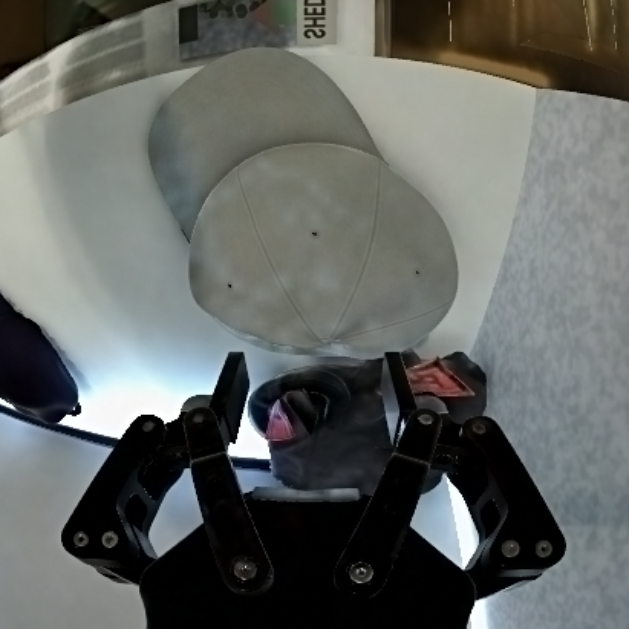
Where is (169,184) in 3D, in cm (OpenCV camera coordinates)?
(-11.1, -9.8, 21.4)

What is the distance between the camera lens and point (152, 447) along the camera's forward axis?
0.093 m

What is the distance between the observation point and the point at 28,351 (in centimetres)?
30.2

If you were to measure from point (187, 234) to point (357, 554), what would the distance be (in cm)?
24.5

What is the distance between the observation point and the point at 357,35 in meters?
0.255

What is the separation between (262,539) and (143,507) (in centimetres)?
5.0

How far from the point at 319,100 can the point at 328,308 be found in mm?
137

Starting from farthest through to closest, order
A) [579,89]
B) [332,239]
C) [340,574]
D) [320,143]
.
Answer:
[579,89], [320,143], [332,239], [340,574]

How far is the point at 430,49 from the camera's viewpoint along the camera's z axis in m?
0.226

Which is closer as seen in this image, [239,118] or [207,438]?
[207,438]

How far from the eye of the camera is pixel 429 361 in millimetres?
272

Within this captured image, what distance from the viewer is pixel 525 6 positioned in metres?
0.172

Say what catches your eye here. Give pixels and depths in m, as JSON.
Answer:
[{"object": "grey cap", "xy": [381, 257], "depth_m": 0.163}, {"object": "black cap", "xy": [40, 395], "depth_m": 0.312}]

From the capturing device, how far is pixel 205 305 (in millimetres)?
195

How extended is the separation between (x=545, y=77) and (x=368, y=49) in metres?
0.205

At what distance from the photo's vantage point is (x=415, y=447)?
90mm

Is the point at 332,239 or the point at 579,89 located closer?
the point at 332,239

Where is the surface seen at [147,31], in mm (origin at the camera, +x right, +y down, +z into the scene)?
(-204, -334, 240)
